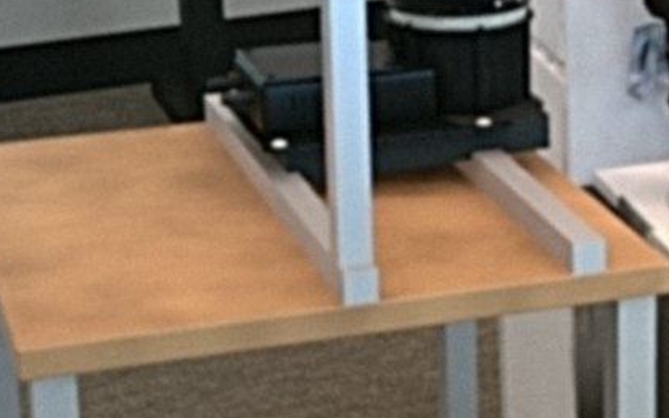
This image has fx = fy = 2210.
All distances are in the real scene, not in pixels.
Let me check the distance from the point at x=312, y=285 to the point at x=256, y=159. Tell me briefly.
Around 19 cm, point to point.
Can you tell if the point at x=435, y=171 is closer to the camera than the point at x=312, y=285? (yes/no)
no
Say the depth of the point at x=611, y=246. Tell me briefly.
Somewhere near 135 cm.
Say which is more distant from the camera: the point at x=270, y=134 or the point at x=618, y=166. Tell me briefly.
The point at x=618, y=166 is further.
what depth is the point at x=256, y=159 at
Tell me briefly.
Approximately 148 cm.
